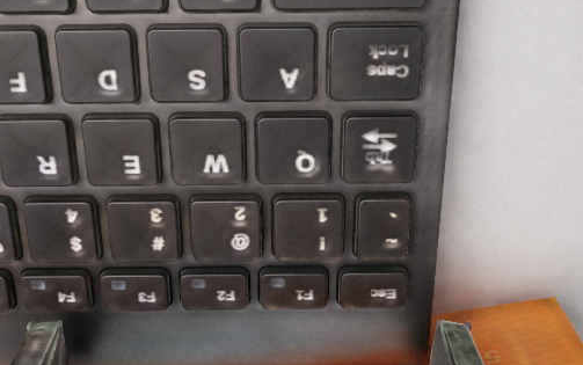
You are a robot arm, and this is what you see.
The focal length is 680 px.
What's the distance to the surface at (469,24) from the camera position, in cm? 15.3
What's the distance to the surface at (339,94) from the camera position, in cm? 14.1
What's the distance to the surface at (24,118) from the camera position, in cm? 14.1
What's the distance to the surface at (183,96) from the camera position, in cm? 14.0
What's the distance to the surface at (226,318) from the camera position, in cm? 16.3
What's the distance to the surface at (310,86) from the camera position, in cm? 14.0
